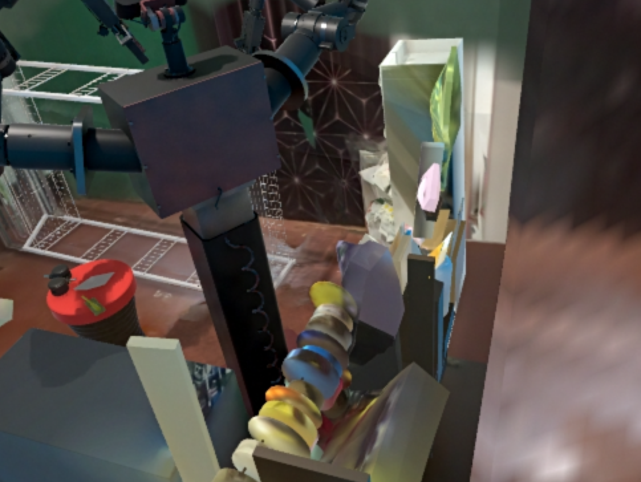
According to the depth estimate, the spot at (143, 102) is 1.12 m from the camera.
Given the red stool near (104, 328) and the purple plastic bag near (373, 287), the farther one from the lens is the red stool.
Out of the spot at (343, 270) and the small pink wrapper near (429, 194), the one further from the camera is the spot at (343, 270).
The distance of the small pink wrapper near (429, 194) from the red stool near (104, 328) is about 1.17 m.
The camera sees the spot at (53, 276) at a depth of 1.81 m.
